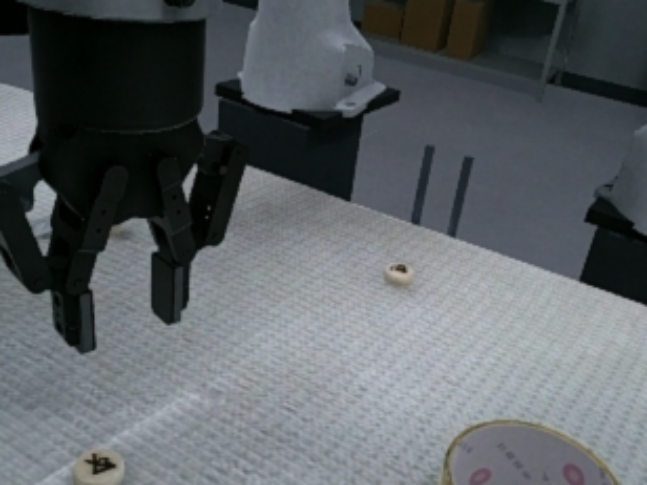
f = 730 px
Compare the depth of the spot at pixel 57,217 and the spot at pixel 66,66; which is closer to the camera?
Answer: spot at pixel 66,66
Compare the depth of the spot at pixel 274,68 and the spot at pixel 91,343; which is closer to the camera?
Answer: spot at pixel 91,343
Compare the depth of the spot at pixel 177,301 and the spot at pixel 1,202; which is closer to the camera?
Answer: spot at pixel 1,202
Depth to the spot at pixel 232,82, please. (in inches)
Answer: 38.2
The spot at pixel 91,343 is how far from the spot at pixel 66,66 (inches)?
Answer: 5.7
